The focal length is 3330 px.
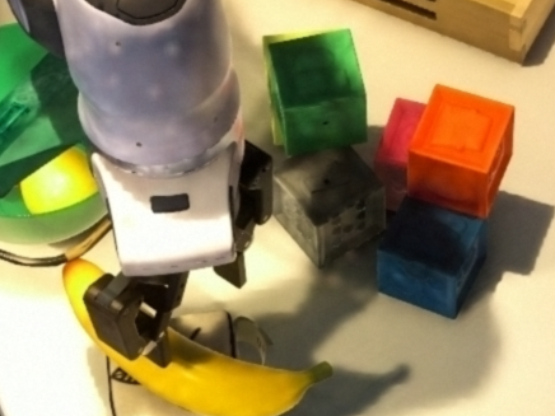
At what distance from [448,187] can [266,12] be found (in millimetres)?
243

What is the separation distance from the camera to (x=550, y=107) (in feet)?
7.32

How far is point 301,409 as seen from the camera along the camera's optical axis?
6.921 ft

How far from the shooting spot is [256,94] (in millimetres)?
2245

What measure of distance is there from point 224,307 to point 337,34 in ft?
0.62

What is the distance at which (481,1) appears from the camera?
2.21m

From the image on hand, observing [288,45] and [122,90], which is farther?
[288,45]

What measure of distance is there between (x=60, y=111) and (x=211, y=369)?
0.22 metres

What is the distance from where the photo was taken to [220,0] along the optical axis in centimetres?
173.9

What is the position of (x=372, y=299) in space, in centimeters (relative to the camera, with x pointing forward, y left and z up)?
(215.2, -6.1, -5.9)

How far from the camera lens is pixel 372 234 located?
7.139 ft

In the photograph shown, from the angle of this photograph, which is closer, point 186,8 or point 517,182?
point 186,8

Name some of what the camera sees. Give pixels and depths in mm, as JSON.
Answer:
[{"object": "orange cube", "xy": [457, 177], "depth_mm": 2095}, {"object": "green cube", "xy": [334, 99], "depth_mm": 2108}, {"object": "grey cube", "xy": [321, 199], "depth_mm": 2136}, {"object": "blue cube", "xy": [430, 261], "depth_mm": 2106}]

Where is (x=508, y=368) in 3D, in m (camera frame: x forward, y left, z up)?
(2.120, -0.147, -0.102)

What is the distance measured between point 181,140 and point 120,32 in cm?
9.9

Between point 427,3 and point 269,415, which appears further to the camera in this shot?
point 427,3

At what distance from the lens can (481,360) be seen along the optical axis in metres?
2.12

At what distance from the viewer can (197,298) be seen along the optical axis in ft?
7.08
